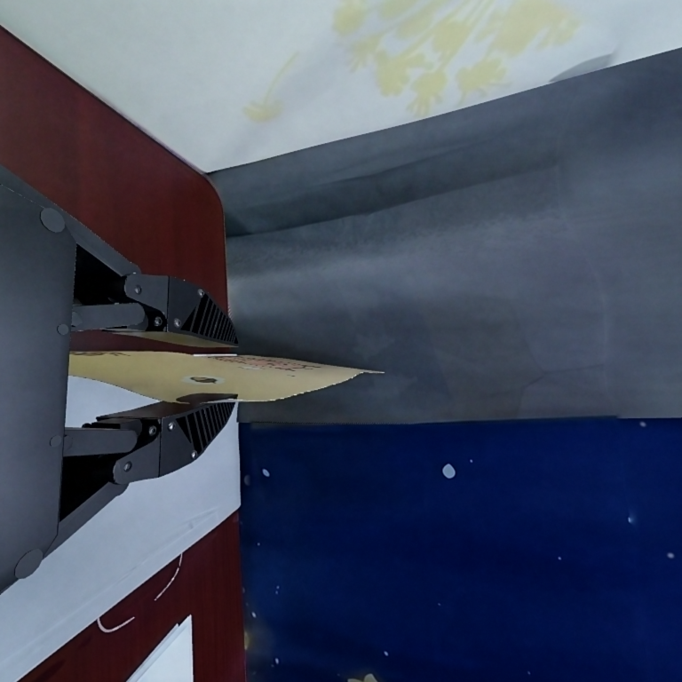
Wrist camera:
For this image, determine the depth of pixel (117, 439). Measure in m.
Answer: Pixel (117, 439) sits about 0.098 m away.
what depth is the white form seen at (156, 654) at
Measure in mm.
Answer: Estimated at 341 mm.
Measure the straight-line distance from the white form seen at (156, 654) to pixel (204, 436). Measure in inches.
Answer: 15.1 in or so.
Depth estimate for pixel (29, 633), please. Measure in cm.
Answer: Maybe 24.3 cm.
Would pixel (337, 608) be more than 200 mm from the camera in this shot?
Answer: Yes
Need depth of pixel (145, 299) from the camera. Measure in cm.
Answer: About 10.9 cm.
